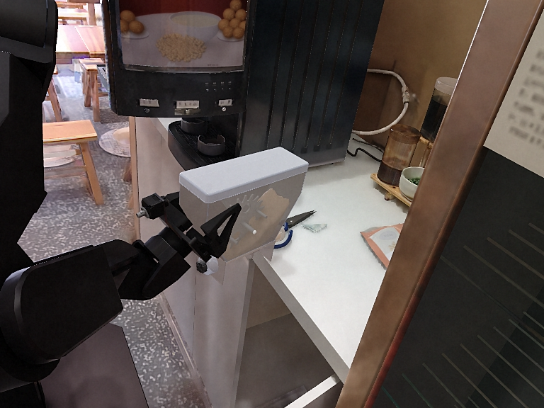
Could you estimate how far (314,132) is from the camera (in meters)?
1.176

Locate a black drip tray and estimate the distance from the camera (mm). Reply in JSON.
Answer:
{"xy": [178, 142], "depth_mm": 1168}

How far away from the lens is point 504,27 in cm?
35.0

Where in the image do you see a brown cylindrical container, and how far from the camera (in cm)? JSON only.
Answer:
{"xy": [399, 159], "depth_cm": 112.1}

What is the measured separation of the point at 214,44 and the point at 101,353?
108.3 centimetres

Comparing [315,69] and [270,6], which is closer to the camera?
[270,6]

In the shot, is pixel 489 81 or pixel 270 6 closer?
pixel 489 81

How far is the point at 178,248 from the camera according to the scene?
0.664 m

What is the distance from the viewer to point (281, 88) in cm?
104.4

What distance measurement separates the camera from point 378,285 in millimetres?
886

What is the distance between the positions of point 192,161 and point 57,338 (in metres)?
0.786

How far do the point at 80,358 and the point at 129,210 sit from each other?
1228 mm

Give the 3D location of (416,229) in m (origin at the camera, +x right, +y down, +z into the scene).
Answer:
(0.157, 0.028, 0.470)

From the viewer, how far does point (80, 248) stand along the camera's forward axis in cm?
45.2

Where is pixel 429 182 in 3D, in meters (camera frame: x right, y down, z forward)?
(0.161, -0.022, 0.444)

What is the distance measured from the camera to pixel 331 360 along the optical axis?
751mm

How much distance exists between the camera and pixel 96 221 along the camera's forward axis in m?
2.390

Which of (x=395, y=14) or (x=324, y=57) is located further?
(x=395, y=14)

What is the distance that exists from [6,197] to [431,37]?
1144 mm

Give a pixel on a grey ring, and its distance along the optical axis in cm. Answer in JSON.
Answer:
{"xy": [196, 125], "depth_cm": 120.1}

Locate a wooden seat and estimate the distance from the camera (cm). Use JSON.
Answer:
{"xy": [52, 129], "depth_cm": 233.6}
